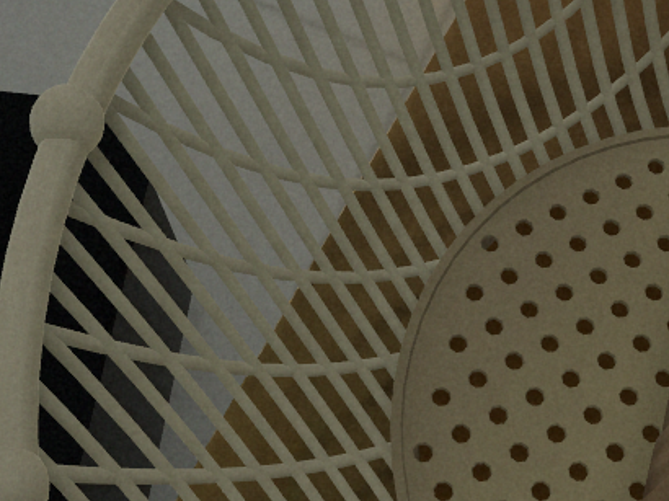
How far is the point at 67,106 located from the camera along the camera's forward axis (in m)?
0.150

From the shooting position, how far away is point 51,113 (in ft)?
0.491

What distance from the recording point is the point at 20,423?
0.438ft

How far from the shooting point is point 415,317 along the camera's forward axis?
21.0 centimetres

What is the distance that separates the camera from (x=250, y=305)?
0.184 meters

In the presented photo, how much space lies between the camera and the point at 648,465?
196 millimetres

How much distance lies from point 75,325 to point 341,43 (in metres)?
0.597

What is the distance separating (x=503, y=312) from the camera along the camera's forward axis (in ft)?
0.691

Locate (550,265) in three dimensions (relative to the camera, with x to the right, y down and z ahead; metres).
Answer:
(0.045, 0.003, 0.215)

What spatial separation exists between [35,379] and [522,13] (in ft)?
0.417

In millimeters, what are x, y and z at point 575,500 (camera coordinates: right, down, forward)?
(46, 47, 194)

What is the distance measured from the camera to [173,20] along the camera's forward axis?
0.552ft
